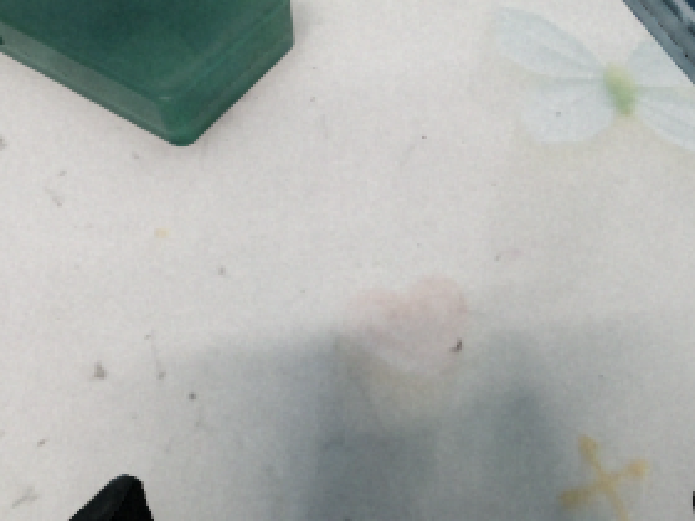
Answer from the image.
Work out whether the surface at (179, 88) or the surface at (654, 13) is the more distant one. the surface at (654, 13)
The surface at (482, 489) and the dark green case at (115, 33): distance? 0.186 m
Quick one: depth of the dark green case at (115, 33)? 0.195 m
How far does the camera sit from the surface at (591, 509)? 0.148 m
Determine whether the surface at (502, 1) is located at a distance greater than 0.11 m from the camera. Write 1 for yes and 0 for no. 1
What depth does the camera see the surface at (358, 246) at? 0.184 m
